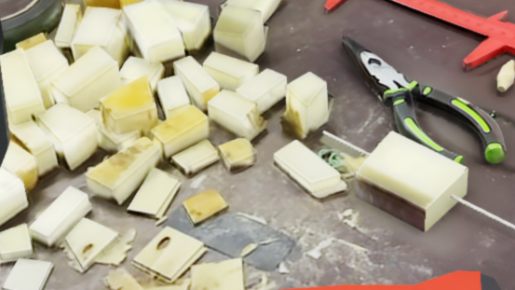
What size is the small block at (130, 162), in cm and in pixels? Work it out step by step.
Physical span ≈ 5.0 cm
Endpoints: (94, 194), (153, 143)
Apparent span = √((153 − 94)² + (194 − 143)²) = 78 px
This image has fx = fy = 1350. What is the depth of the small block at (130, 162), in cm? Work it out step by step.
Depth = focal length × physical span / apparent span = 1350 × 5.0 / 78 = 86.5 cm
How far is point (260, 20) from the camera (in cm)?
95.9
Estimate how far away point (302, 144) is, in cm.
87.0
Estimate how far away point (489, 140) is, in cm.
86.2
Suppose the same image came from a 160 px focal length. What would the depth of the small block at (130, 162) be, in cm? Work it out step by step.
Depth = focal length × physical span / apparent span = 160 × 5.0 / 78 = 10.3 cm
